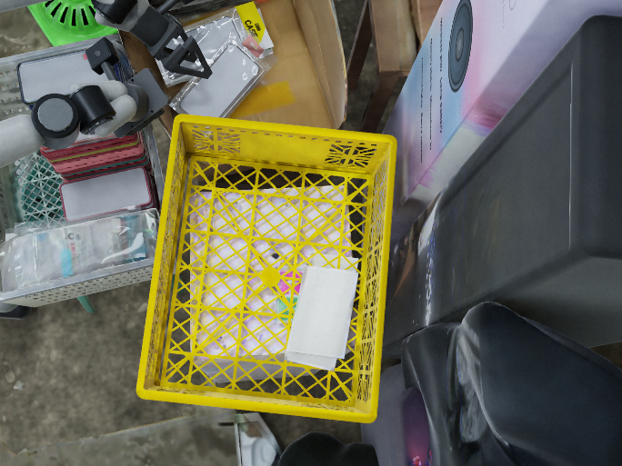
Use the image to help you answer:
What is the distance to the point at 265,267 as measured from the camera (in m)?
1.160

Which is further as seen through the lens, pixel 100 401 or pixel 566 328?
pixel 100 401

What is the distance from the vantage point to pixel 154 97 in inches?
46.03

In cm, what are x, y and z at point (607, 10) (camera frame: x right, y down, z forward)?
(30.0, -22.6, 80.0)

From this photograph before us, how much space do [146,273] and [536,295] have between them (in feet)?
2.307

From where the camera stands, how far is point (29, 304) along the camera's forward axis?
1.384 m

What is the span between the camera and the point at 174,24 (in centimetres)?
125.2

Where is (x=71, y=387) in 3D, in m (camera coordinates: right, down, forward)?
(-0.625, 0.403, 1.969)

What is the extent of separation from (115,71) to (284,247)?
43.9 cm

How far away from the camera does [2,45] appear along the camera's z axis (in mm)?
2170

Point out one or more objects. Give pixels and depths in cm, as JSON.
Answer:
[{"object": "yellow plastic crate", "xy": [255, 150], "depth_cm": 116.6}, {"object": "grey plastic basket", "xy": [1, 197], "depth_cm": 140.3}]

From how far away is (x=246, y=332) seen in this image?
3.762 ft

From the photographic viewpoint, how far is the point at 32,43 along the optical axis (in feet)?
7.148

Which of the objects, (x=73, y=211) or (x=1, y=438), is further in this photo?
(x=1, y=438)

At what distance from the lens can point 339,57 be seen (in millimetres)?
1252

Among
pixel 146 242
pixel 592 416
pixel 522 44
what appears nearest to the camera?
pixel 522 44

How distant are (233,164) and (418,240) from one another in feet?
1.653

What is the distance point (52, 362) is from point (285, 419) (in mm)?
627
